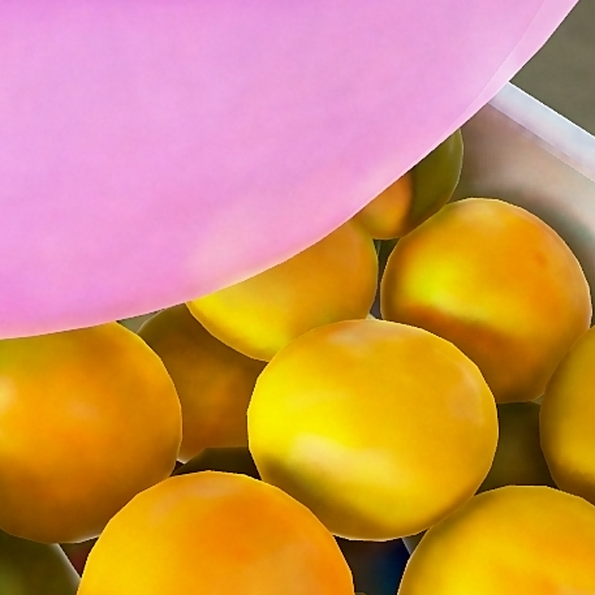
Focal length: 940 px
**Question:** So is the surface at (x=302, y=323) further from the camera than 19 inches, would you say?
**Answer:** No

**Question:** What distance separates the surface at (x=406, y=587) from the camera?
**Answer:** 8.9 inches

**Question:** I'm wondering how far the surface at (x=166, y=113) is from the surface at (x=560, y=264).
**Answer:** 7.0 inches

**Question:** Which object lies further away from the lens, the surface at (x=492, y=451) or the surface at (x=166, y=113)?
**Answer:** The surface at (x=492, y=451)

